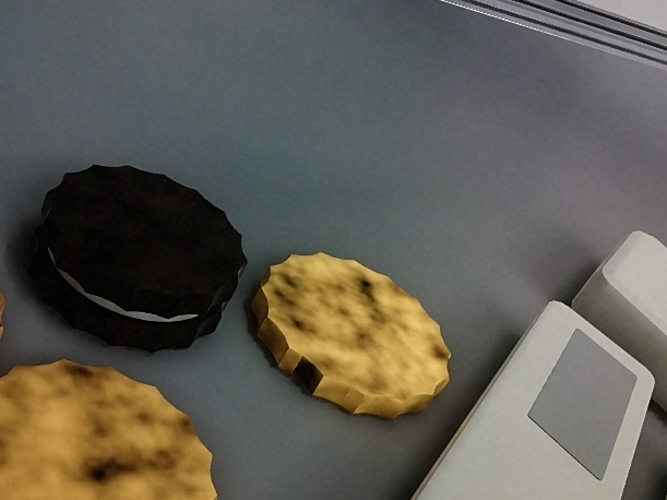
The camera is separated from the dark biscuit near (105, 249) by 0.189 m.
Between pixel (275, 413) and pixel (305, 238), the one that comes first in depth is pixel (275, 413).
The z-distance from the camera to the golden-brown biscuit near (310, 319) is 0.218 m.
The distance separating the dark biscuit near (105, 249) and the golden-brown biscuit near (310, 319) is roughly 0.053 m.
Seen from the camera, pixel (135, 170) lies at a depth of 0.216 m.
